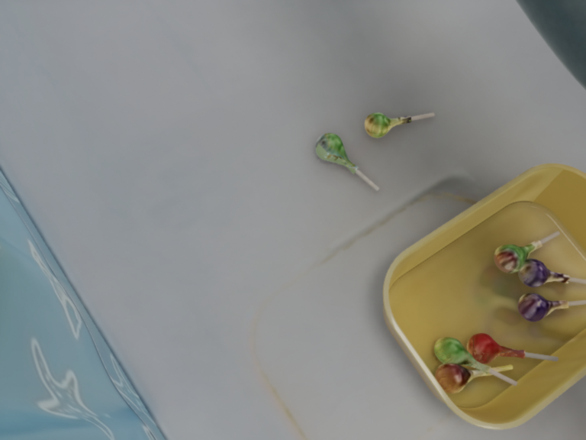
Input: Camera distance of the dark red lollipop at (455, 378)? Tell me briefly.
Output: It's about 469 mm away.
Input: Between the dark red lollipop at (455, 378) and point (374, 187), what's the distance? Tell me briefly.
Output: Estimated: 200 mm.
Input: Estimate the distance from the camera to the green lollipop at (330, 150). Tell me briefly.
Output: Somewhere near 542 mm.
Input: What's the length of the vector from the green lollipop at (330, 150) to point (426, 355)? Tell me briefly.
Output: roughly 220 mm
Input: What's the camera depth reading for the purple lollipop at (526, 306)? Tell me briefly.
Output: The depth is 500 mm.
Input: How far into the scene is point (439, 327), counting from the camera? Tell me briefly.
Output: 510 mm.
Input: how far is it the purple lollipop at (526, 306) to point (550, 347)
Tell me briefly.
Output: That's roughly 49 mm.
Input: Less than 1000 mm between the lens and point (374, 187)?
Output: Yes
